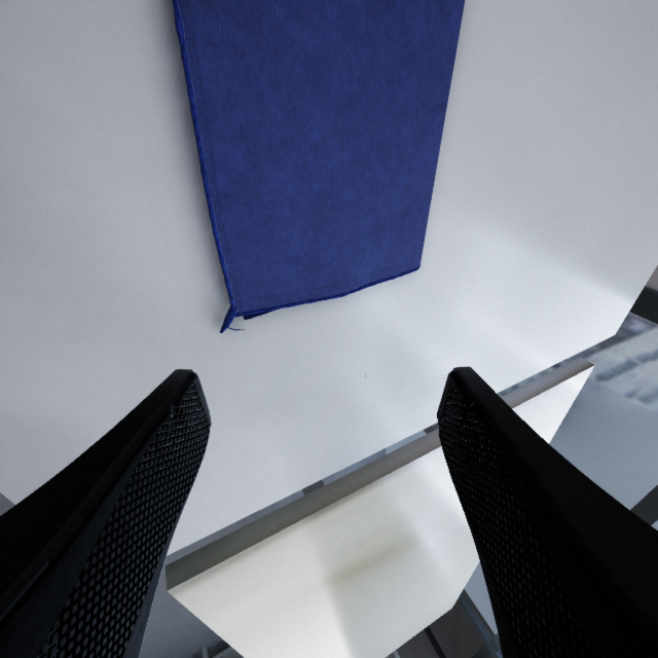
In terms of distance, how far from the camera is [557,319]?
16.24 inches

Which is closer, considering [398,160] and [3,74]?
[3,74]

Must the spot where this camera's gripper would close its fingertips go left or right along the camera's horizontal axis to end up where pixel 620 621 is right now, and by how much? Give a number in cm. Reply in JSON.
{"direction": "right", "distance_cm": 3.7}

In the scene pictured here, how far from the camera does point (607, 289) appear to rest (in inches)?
16.94

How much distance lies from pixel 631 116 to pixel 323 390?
0.343 m

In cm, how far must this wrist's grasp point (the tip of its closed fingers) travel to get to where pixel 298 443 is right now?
23.1

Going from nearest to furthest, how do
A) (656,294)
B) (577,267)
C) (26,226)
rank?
(26,226) < (577,267) < (656,294)

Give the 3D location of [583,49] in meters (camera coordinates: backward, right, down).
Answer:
(-0.218, 0.167, -0.184)

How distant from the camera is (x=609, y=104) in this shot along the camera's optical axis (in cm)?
25.5

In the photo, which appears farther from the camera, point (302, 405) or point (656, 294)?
point (656, 294)

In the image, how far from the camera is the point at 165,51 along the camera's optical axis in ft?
0.430

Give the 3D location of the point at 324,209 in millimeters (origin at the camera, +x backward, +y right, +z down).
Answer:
(-186, -3, -67)

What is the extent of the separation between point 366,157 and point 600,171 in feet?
0.825

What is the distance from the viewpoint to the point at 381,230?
0.704 feet

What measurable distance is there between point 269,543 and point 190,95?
43.0cm

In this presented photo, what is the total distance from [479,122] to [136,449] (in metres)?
0.253

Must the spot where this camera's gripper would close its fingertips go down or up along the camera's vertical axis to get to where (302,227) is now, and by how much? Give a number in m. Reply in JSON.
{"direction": "up", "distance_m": 0.078}

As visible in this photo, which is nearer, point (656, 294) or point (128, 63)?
point (128, 63)

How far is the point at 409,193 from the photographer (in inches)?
8.30

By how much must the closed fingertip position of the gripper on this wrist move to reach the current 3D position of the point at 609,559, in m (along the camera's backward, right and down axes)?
(0.051, 0.040, 0.011)

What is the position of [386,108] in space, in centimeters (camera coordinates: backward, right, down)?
(-17.4, 3.0, -11.6)

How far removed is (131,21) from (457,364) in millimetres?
355

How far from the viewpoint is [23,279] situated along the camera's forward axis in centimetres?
14.9

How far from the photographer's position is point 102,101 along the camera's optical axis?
13.0cm

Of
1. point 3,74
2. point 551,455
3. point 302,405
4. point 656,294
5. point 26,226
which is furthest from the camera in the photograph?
point 656,294

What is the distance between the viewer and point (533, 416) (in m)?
0.571

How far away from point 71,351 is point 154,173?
103mm
